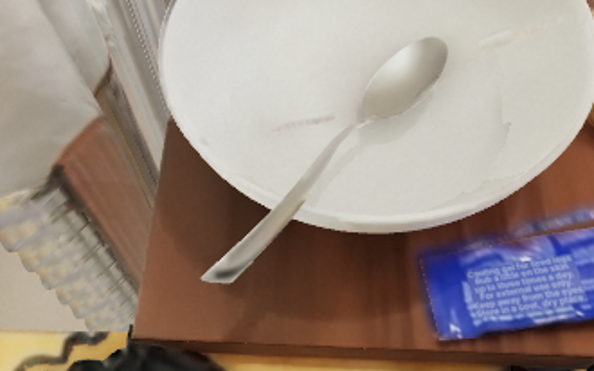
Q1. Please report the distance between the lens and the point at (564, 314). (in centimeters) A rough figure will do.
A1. About 27 centimeters

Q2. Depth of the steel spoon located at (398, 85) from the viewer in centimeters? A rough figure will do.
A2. About 32 centimeters

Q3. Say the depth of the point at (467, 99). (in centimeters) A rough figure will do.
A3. About 31 centimeters

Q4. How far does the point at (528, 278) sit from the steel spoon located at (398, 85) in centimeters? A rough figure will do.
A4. About 11 centimeters

